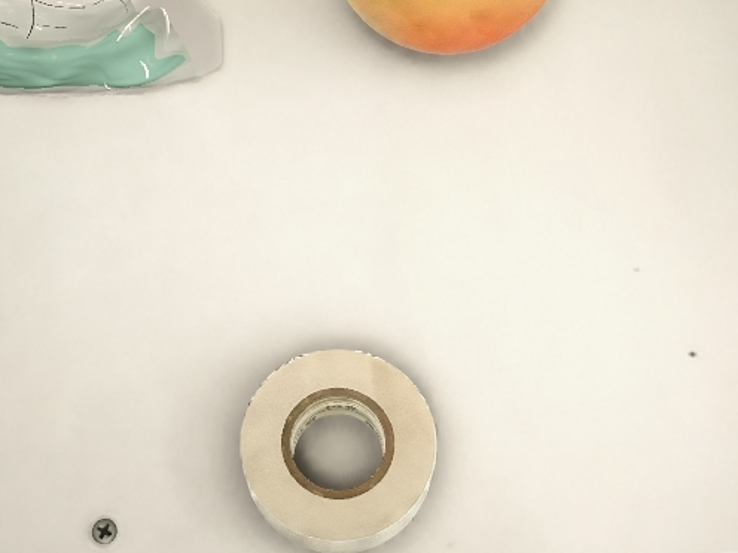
From the camera, how far is the masking tape roll seen at (347, 387)?
A) 0.17 m B) 0.08 m C) 0.36 m D) 0.78 m

C) 0.36 m

For this image, determine the depth of pixel (698, 427).
A) 0.71 m B) 0.20 m C) 0.38 m D) 0.11 m

C) 0.38 m

Using depth, how far is the masking tape roll seen at (347, 387) from pixel (402, 189)?
A) 0.16 m B) 0.35 m C) 0.08 m D) 0.03 m

C) 0.08 m

Can you tell how far pixel (250, 306) is from the camera?
A) 0.59 m B) 0.39 m C) 0.89 m D) 0.26 m

B) 0.39 m

What depth does the camera see pixel (737, 479) at?
A) 0.77 m B) 0.09 m C) 0.18 m D) 0.37 m

D) 0.37 m

How far is pixel (186, 137) from me, looking through this camera?
A) 0.14 m B) 0.08 m C) 0.24 m D) 0.41 m

D) 0.41 m

